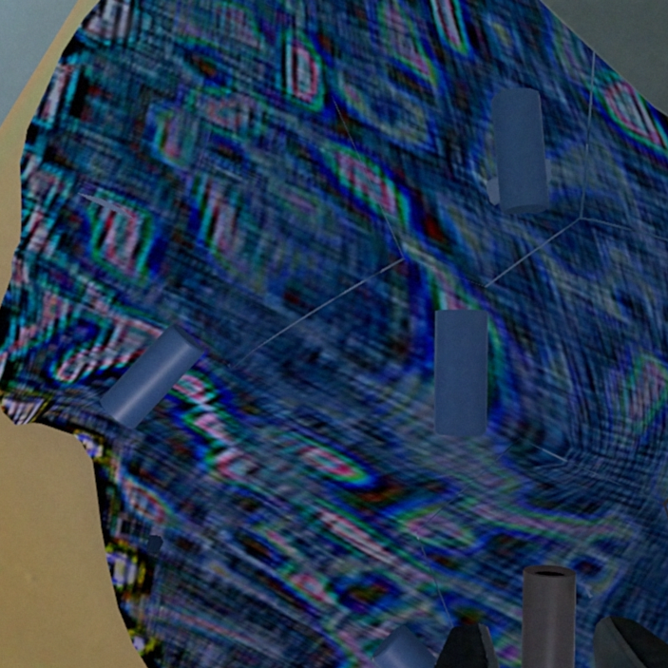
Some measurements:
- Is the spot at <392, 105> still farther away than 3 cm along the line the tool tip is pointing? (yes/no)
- Yes.
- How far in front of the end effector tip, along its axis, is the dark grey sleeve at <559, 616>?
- 1.3 cm.
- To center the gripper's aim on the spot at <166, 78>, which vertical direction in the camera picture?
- Up.
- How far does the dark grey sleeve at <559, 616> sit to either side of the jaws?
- Right: 0.5 cm.
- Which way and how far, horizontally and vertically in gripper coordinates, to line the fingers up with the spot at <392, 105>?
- Left: 2.2 cm, then up: 7.4 cm.
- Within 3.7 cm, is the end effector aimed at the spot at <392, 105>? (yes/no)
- No.
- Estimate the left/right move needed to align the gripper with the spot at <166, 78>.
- Left: 6.5 cm.
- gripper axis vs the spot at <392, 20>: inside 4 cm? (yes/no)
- No.
